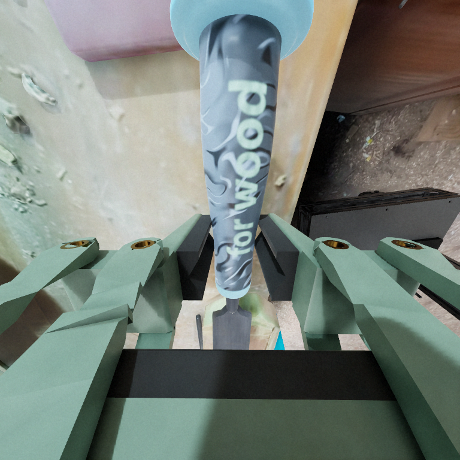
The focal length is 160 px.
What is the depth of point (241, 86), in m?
0.054
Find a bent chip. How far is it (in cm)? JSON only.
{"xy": [41, 96], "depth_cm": 10.3}
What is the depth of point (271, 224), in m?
0.080
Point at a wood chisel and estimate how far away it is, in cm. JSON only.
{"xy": [235, 115], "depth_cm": 5.7}
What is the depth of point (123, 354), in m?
0.022
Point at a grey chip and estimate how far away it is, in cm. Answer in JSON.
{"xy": [15, 128], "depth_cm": 11.1}
